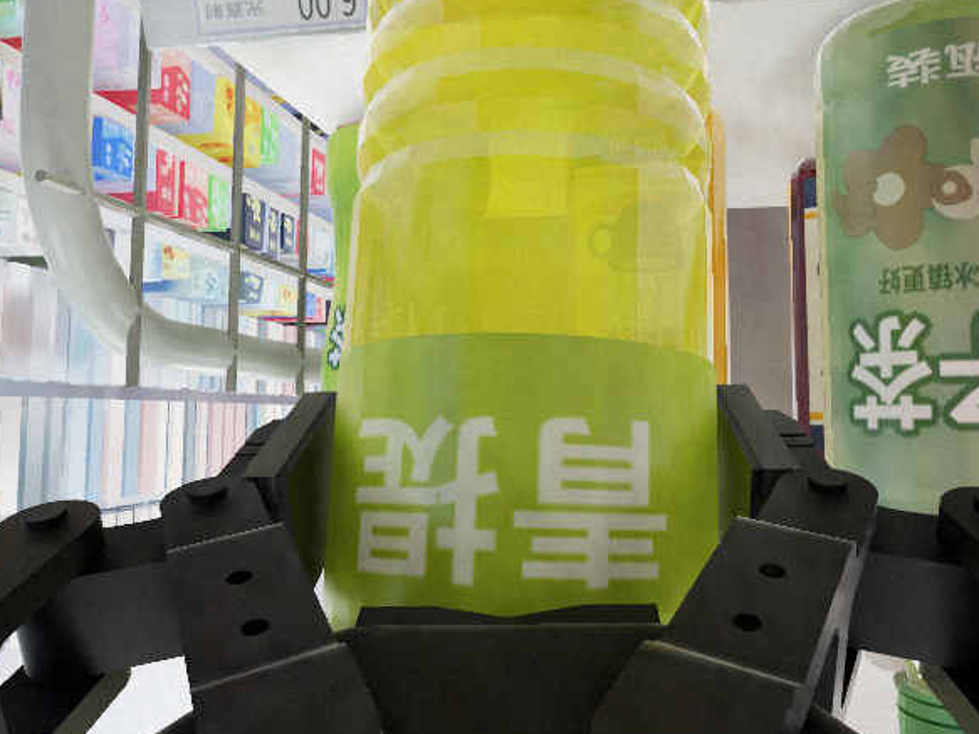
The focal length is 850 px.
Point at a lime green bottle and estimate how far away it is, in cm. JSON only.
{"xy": [467, 368], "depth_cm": 11.7}
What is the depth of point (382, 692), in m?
0.075
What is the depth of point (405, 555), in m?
0.115
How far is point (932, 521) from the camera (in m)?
0.109
